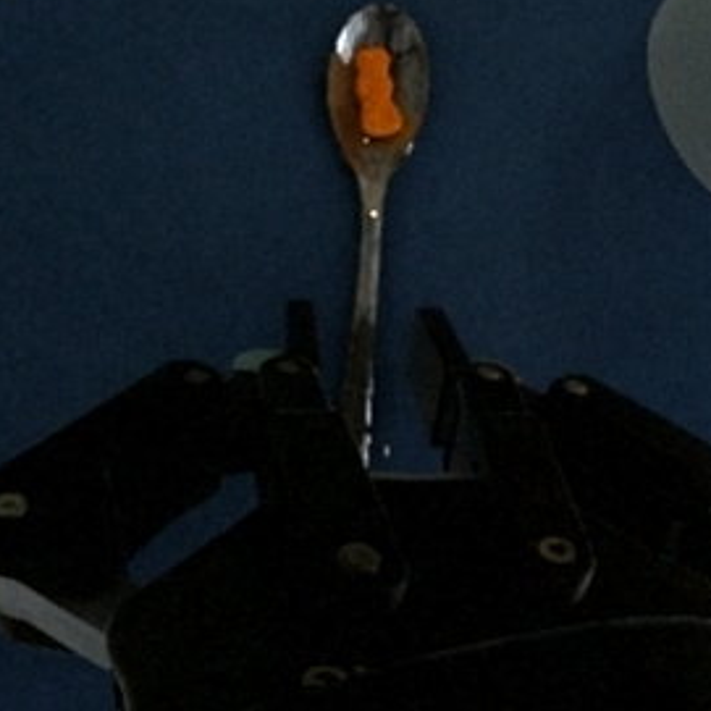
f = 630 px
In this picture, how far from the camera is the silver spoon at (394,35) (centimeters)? 18.7
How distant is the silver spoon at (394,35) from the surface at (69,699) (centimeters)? 25.0
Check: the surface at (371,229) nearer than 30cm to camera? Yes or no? Yes.
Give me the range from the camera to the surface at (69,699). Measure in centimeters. 18.0
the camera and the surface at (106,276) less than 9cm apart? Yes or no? No.
